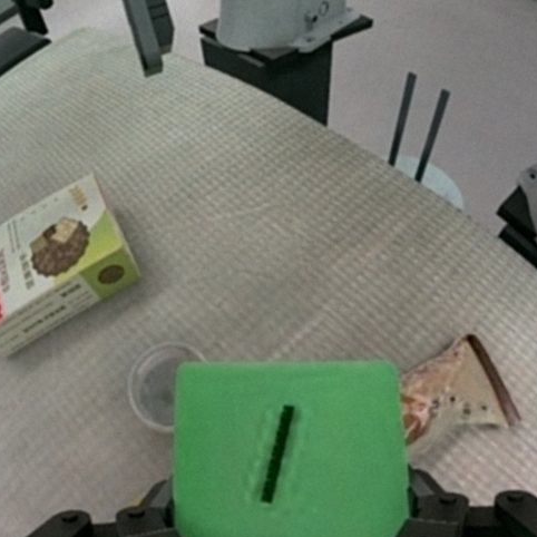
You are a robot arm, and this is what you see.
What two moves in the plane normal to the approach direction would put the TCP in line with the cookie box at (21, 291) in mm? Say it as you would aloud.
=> left by two hundred eleven millimetres, then up by eighty-three millimetres
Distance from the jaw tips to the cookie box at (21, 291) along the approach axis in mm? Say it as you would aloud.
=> one hundred thirty-nine millimetres
